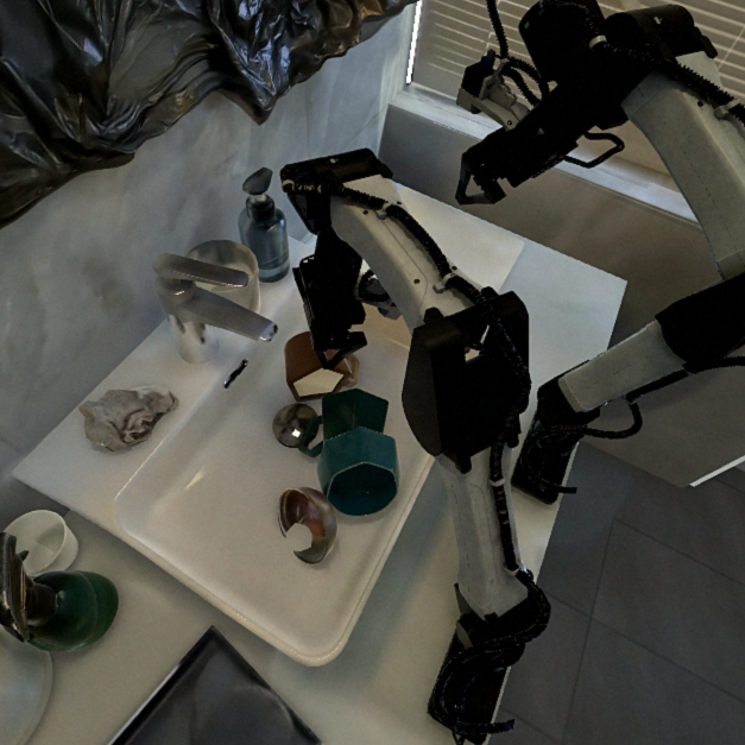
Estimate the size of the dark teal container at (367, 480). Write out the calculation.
Real size ≈ 11.6 cm
Opposite edges: (358, 426), (358, 516)
Size in the image = 516 − 426 = 90 px
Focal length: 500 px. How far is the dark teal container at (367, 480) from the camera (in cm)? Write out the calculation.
Depth = focal length × real size ÷ size in the image = 500 × 11.6 ÷ 90 = 64.4 cm
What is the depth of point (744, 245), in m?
0.39
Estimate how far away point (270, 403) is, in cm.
74.1
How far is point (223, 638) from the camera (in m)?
0.58
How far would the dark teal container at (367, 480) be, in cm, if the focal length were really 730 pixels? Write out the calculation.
Depth = focal length × real size ÷ size in the image = 730 × 11.6 ÷ 90 = 94.1 cm
